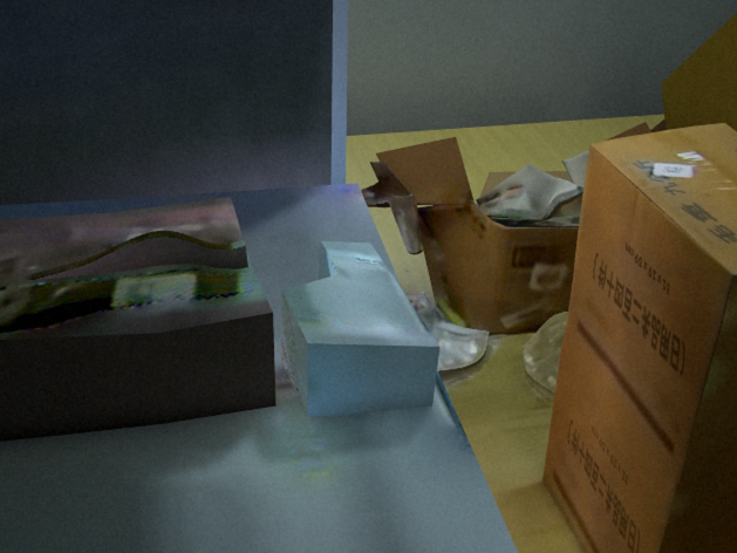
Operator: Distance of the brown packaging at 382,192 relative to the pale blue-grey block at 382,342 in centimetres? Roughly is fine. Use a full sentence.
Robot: A straight line from the pale blue-grey block at 382,342 to the brown packaging at 382,192 would be 126 centimeters long.
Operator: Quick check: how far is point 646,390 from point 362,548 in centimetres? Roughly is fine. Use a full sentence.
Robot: In the real scene, point 646,390 and point 362,548 are separated by 84 centimeters, point to point.
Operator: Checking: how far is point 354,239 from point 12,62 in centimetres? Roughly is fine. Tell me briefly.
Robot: The estimated distance from point 12,62 to point 354,239 is 24 centimeters.
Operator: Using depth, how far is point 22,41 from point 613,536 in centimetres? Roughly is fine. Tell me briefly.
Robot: As the crow flies, point 22,41 to point 613,536 is 104 centimeters.
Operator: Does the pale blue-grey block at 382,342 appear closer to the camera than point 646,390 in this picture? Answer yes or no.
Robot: yes
